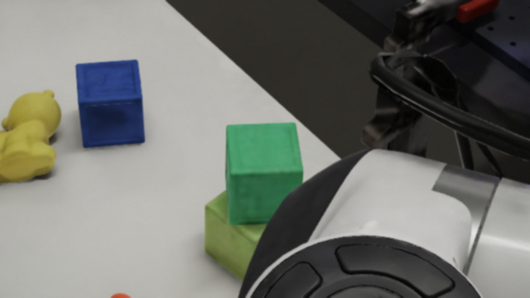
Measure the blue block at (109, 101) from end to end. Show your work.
Actual span ≈ 7.4 cm
Edges: (106, 61), (113, 145)
Span in the image = √((113 − 106)² + (145 − 61)²) = 84 px
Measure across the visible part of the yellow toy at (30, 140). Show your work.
Actual span ≈ 7.7 cm
Edges: (30, 92), (30, 178)
Span in the image = 178 − 92 = 86 px
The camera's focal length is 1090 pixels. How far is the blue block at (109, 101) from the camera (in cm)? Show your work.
Distance from the camera = focal length × actual span / span in the image = 1090 × 7.4 / 84 = 96.0 cm
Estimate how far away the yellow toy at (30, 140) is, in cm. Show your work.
Distance from the camera = focal length × actual span / span in the image = 1090 × 7.7 / 86 = 97.6 cm
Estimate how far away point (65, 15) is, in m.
1.10
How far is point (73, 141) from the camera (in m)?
0.96
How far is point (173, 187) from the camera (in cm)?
92.7
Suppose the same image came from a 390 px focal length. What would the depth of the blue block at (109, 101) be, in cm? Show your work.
Distance from the camera = focal length × actual span / span in the image = 390 × 7.4 / 84 = 34.4 cm
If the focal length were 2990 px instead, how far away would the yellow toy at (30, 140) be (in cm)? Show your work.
Distance from the camera = focal length × actual span / span in the image = 2990 × 7.7 / 86 = 267.7 cm
